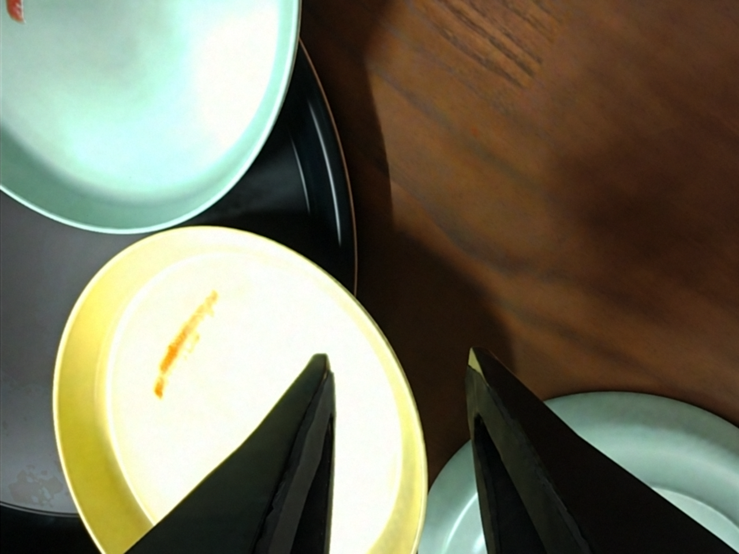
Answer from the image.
Prompt: Gripper aimed at point (410,0), within 1 inch? Reply YES or NO.
Response: NO

Prompt: How far left/right must the TCP travel to sit in line with point (15,138)? Tell me briefly.
Response: For point (15,138): 6.7 inches to the left.

Prompt: Should you shift left or right to be lined up with point (15,294)? Tell me briefly.
Response: Going by the photo, left.

Prompt: How far ahead, along the approach direction, is point (15,138) from the gripper fingers? Answer in a sentence.
Response: Point (15,138) is 5.4 inches ahead.

Prompt: If we only count the gripper's forward direction, how far is point (15,294) from the fingertips? Tell me briefly.
Response: 4.5 inches ahead.

